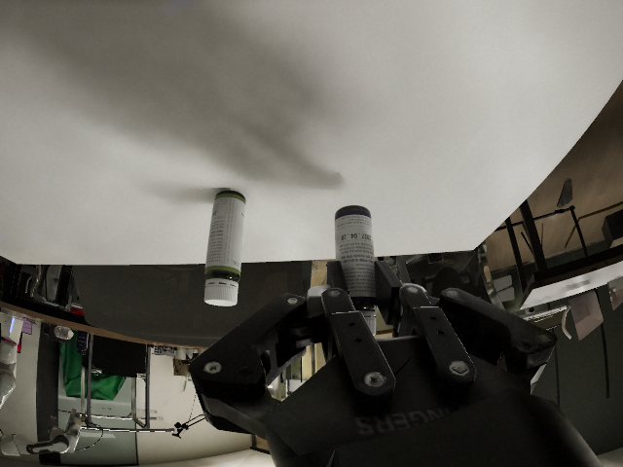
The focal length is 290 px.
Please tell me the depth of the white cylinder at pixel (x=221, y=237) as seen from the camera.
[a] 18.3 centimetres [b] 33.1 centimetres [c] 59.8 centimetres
a
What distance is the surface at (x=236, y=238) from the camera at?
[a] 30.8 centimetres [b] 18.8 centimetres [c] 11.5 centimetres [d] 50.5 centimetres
b
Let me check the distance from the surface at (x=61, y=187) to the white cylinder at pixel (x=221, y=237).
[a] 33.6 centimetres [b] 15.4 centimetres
b
